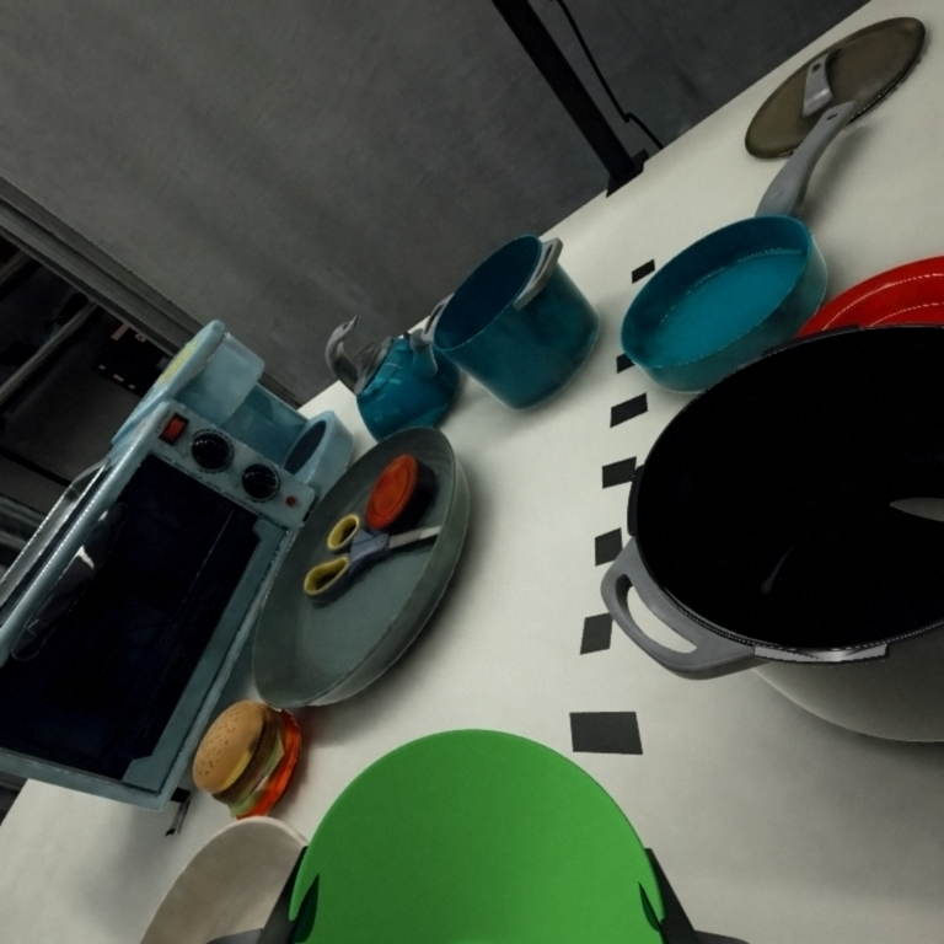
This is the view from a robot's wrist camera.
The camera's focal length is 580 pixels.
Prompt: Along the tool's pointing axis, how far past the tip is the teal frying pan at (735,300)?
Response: 188 millimetres

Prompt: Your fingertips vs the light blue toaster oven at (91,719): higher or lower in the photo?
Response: lower

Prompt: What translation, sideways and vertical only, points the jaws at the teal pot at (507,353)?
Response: right by 24 millimetres; up by 208 millimetres

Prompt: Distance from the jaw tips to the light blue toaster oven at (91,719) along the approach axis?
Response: 309 millimetres

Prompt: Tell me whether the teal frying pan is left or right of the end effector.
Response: right

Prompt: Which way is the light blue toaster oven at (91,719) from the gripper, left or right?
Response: left

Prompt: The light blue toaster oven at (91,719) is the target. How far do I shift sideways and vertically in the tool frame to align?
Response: left by 299 millimetres; down by 68 millimetres

